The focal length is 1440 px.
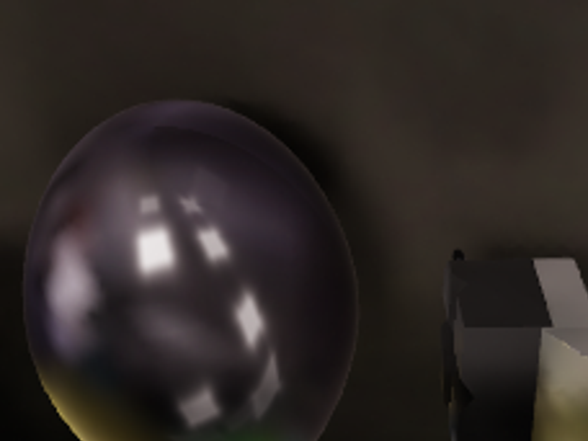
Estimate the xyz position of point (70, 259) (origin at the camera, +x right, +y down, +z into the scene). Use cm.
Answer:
(-2.4, 0.4, 15.4)

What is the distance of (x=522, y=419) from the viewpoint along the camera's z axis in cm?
15.7

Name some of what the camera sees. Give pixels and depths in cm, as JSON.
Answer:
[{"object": "dark glossy ovoid", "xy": [205, 344], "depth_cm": 15.3}]

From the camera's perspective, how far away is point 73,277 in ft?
0.51

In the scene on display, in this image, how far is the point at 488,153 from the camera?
18.0 centimetres

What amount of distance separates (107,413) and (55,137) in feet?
0.14

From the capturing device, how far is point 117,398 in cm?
15.7

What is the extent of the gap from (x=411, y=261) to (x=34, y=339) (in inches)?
2.11

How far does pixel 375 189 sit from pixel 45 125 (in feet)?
0.14

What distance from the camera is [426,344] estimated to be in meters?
0.20

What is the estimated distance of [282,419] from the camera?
0.16 m

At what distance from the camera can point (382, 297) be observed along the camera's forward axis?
0.644ft

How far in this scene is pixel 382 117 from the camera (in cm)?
17.9

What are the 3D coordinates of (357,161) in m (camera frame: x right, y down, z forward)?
(0.008, -0.008, 0.183)
